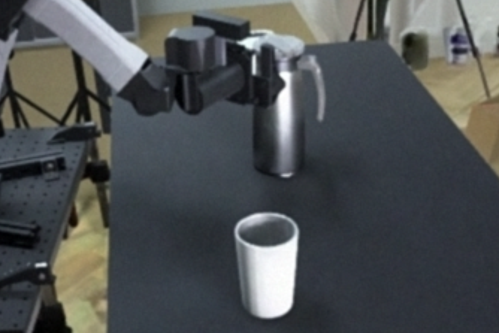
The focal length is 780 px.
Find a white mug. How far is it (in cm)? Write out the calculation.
Position in the image: (274, 251)
Edges: (266, 213), (266, 318)
Size in pixels = 318 - 213 = 105 px
Actual size ≈ 14.4 cm
Depth = focal length * actual size / size in pixels = 780 * 14.4 / 105 = 107.0 cm
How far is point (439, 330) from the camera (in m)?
1.047
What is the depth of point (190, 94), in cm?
114.9
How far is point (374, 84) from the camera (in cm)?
173.5
